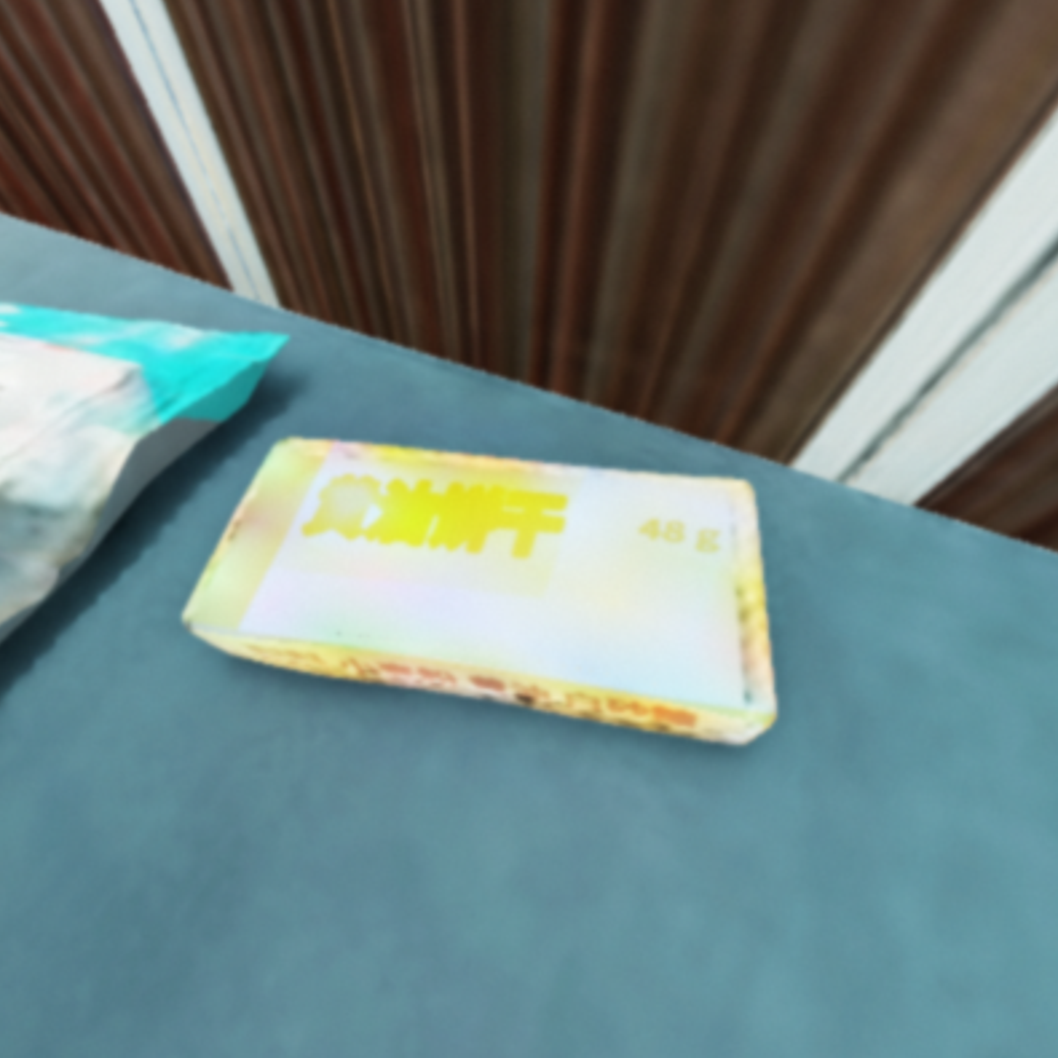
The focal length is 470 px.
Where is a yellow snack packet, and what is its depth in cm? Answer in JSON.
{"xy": [638, 606], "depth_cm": 11.9}
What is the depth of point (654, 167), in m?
0.179
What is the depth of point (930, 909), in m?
0.104
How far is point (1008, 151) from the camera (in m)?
0.141
